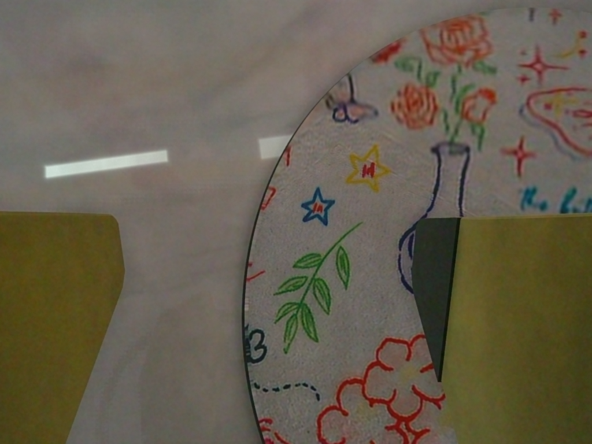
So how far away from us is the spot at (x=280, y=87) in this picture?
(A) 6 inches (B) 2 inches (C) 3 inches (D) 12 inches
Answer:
A
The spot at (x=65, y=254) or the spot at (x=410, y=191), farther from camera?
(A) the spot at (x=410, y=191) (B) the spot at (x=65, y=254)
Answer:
A
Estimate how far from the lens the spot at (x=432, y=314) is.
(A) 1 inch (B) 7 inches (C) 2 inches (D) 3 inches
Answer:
D
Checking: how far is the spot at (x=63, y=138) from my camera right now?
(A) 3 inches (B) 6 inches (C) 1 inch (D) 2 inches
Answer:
B
